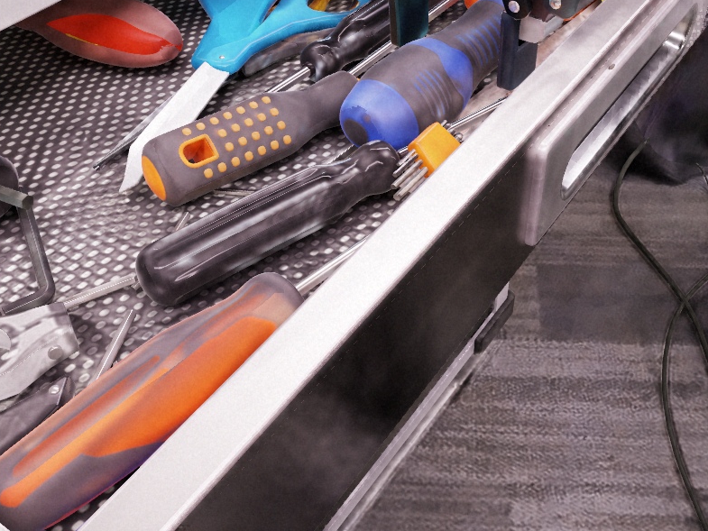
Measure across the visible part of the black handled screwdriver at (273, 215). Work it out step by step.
True size ≈ 2.4 cm
Edge pixels: (260, 189), (289, 244)
Size in the image = √((289 − 260)² + (244 − 189)²) = 62 px
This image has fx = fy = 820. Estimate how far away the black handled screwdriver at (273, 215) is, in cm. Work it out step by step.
Depth = focal length × true size / size in the image = 820 × 2.4 / 62 = 31.7 cm
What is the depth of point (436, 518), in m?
1.05
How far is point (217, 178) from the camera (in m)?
0.33
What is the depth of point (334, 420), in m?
0.23
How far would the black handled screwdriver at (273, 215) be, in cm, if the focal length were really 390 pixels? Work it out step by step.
Depth = focal length × true size / size in the image = 390 × 2.4 / 62 = 15.1 cm
